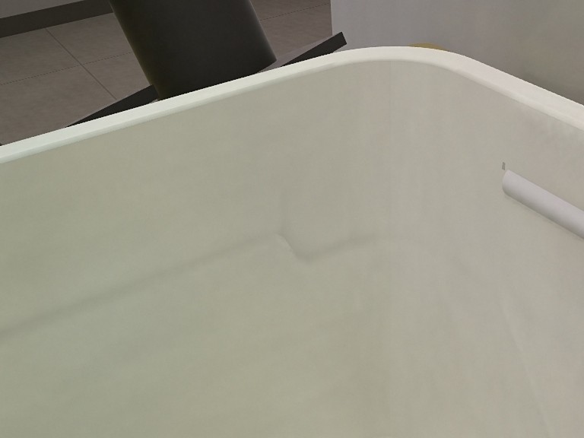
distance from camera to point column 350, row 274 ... 30 cm
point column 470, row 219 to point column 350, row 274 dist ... 6 cm
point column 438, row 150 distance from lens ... 27 cm
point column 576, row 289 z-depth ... 23 cm
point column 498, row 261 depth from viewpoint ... 25 cm
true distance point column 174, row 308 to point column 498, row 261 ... 11 cm
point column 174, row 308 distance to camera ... 27 cm
